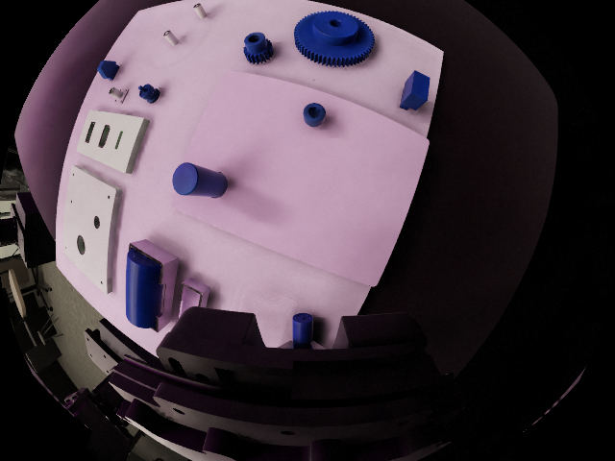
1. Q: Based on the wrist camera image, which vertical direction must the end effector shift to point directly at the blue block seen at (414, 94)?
up
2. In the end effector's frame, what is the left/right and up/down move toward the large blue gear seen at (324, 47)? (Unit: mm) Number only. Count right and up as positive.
+17, +215
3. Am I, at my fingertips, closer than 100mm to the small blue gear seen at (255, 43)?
No.
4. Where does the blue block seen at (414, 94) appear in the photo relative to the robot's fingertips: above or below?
Above.
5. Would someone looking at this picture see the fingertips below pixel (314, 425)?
No.
